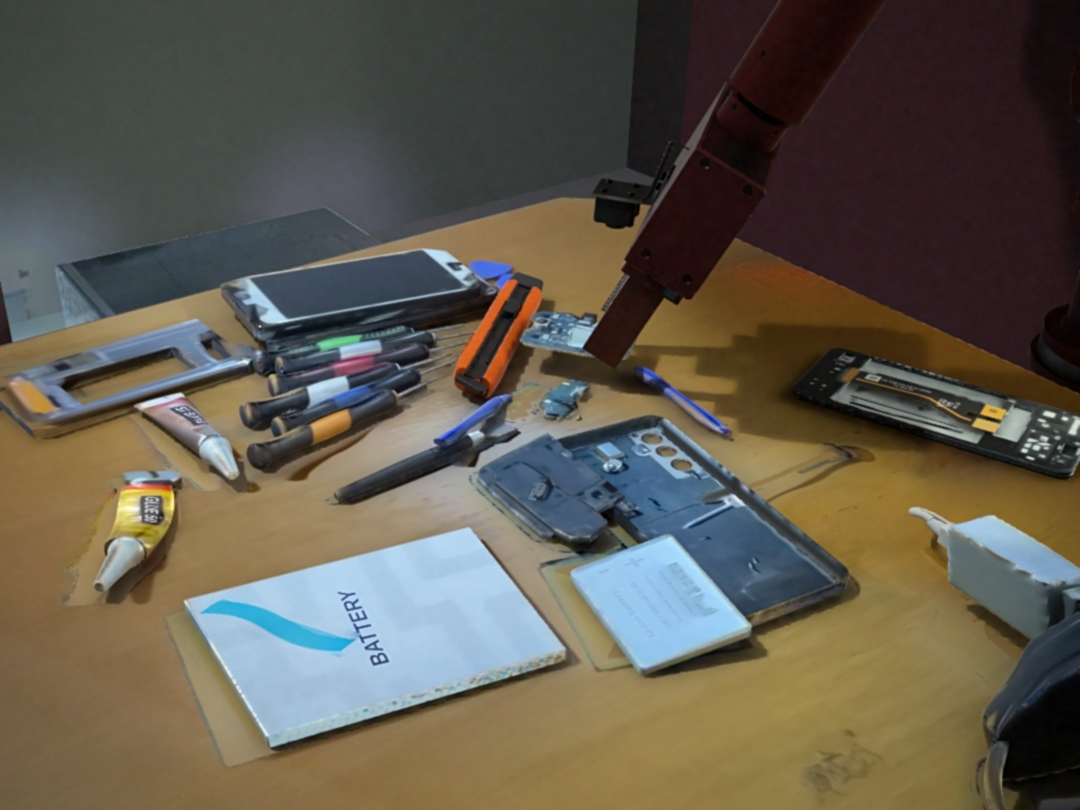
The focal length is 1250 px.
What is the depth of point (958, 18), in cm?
146.2
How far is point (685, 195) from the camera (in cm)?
64.5
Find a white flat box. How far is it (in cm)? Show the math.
Pixel: (391, 653)
Endpoints: (224, 674), (517, 588)
Size in the image = sqrt((517 - 224)^2 + (674 - 588)^2) = 305 px
Physical size ≈ 13.5 cm
Distance from the camera = focal length * physical size / size in the image = 1250 * 13.5 / 305 = 55.3 cm
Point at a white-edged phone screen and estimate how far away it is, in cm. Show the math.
Pixel: (407, 285)
Endpoints: (234, 312), (472, 272)
Size in the image = sqrt((472 - 234)^2 + (312 - 272)^2) = 241 px
Physical size ≈ 16.3 cm
Distance from the camera = focal length * physical size / size in the image = 1250 * 16.3 / 241 = 84.5 cm
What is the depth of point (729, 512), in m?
0.645
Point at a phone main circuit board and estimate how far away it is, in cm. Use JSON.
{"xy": [577, 330], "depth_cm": 77.9}
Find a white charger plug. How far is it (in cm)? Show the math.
Pixel: (1002, 557)
Endpoints: (986, 607), (1033, 538)
Size in the image = sqrt((1033 - 986)^2 + (607 - 538)^2) = 83 px
Physical size ≈ 3.8 cm
Distance from the camera = focal length * physical size / size in the image = 1250 * 3.8 / 83 = 57.2 cm
